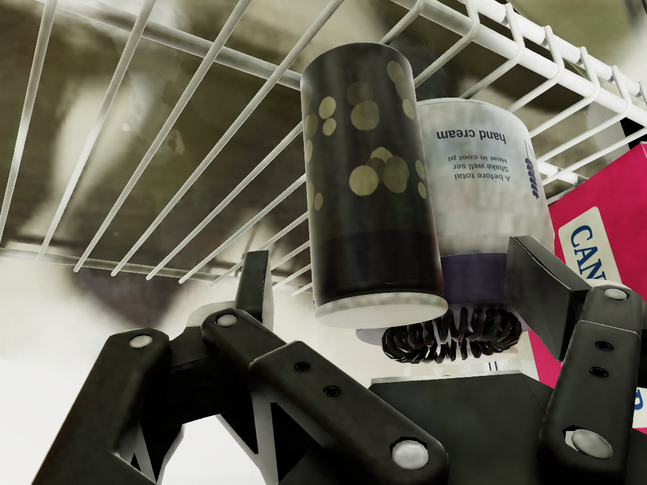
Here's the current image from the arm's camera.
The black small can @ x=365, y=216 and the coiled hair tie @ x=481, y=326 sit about 63mm from each other.
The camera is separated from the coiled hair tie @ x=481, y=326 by 184mm.
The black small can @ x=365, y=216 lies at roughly 155mm from the camera.
